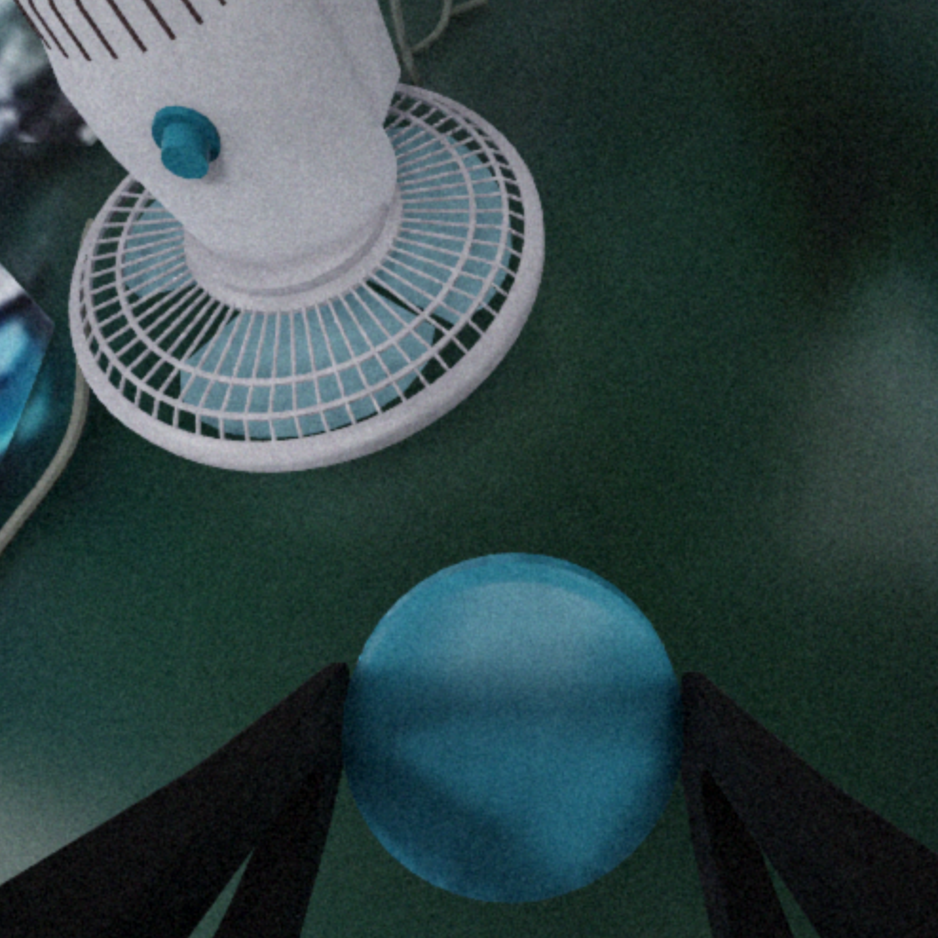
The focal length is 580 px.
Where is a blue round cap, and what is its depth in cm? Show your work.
Pixel: (485, 762)
Opposite edges: (512, 553), (512, 903)
Apparent size = 903 − 553 = 350 px
Real size ≈ 5.8 cm
Depth = focal length × real size ÷ apparent size = 580 × 5.8 ÷ 350 = 9.6 cm
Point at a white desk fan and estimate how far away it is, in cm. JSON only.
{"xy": [223, 25], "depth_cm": 17.2}
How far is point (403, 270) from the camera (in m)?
0.28
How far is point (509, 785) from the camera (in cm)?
9.7
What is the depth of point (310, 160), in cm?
21.0
